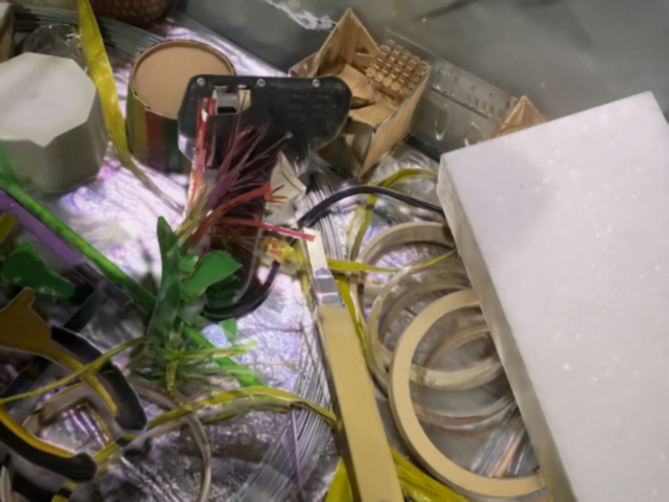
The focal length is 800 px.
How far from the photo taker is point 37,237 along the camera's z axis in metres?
0.39

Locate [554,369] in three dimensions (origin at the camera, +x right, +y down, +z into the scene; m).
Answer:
(0.089, 0.048, 0.323)

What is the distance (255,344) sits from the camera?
383mm

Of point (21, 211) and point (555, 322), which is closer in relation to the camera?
point (555, 322)

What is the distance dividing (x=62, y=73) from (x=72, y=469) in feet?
0.64

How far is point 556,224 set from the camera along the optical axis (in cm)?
34.0

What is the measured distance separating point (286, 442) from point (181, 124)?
0.15 m

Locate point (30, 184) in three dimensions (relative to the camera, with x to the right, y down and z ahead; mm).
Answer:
(-153, -33, 404)

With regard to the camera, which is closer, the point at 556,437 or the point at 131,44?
the point at 556,437

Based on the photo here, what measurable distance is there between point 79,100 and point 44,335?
4.59 inches

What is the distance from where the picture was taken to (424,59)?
428 mm

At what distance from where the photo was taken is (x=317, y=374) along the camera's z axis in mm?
376

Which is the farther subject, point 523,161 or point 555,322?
point 523,161

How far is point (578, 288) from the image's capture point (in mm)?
331

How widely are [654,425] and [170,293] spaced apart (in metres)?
0.21

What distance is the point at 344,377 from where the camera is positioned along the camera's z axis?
0.37 meters

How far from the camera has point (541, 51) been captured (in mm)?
395
